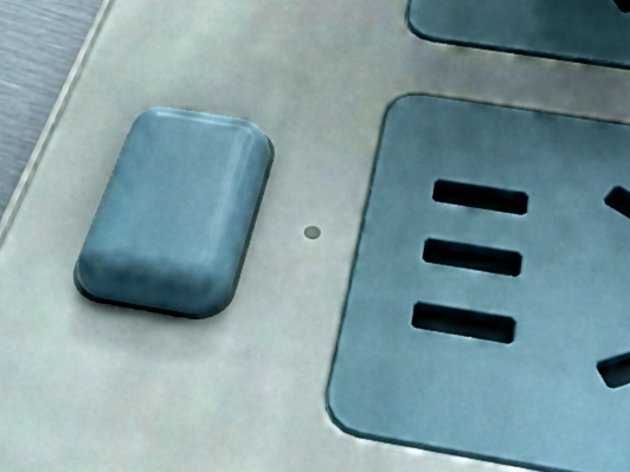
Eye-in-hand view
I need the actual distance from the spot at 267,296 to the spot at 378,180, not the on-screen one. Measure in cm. Roughly 1.5 cm
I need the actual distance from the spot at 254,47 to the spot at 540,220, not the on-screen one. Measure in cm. Roughly 3.2 cm
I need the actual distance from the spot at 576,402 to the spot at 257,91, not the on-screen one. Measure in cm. Roughly 4.0 cm
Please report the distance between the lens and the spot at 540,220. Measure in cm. Roughly 8.4 cm
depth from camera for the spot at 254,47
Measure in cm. Roughly 9.6 cm
